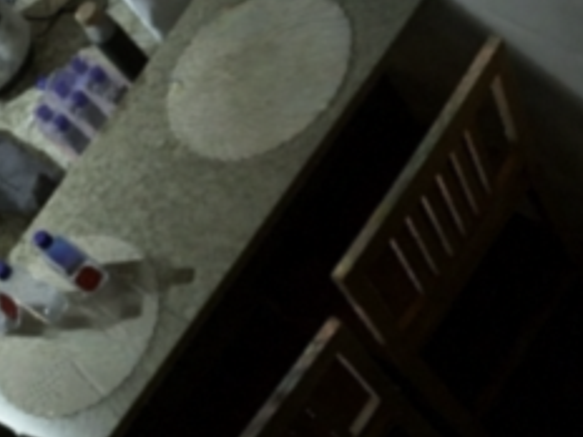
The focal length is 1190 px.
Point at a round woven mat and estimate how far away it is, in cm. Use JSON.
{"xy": [270, 36], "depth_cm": 229.4}
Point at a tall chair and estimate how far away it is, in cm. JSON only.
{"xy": [420, 237], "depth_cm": 202.2}
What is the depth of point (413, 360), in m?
2.270
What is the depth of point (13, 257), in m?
2.437
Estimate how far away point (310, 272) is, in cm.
245.7
